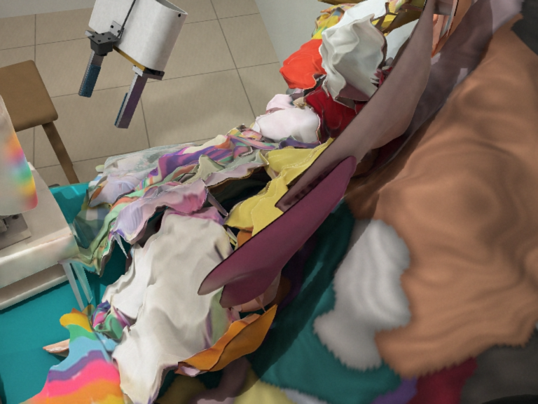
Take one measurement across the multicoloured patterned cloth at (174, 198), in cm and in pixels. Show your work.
Physical size: about 34.2 cm
Endpoints: (65, 271), (261, 141)
Size in the image = sqrt((261 - 65)^2 + (271 - 141)^2) = 235 px
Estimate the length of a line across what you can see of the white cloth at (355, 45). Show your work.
Physical size: about 14.6 cm
Endpoints: (347, 106), (362, 2)
Size in the image = sqrt((362 - 347)^2 + (106 - 2)^2) = 105 px
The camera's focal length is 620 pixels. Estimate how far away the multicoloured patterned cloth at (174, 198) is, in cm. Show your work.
Depth = focal length * physical size / size in the image = 620 * 34.2 / 235 = 90.2 cm
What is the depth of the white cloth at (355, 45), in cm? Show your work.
Depth = focal length * physical size / size in the image = 620 * 14.6 / 105 = 86.2 cm
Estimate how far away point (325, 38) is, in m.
0.846
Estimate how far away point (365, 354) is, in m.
0.580
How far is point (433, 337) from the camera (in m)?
0.559
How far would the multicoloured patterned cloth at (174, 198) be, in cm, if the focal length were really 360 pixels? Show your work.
Depth = focal length * physical size / size in the image = 360 * 34.2 / 235 = 52.4 cm
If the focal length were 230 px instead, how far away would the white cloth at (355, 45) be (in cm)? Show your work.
Depth = focal length * physical size / size in the image = 230 * 14.6 / 105 = 32.0 cm
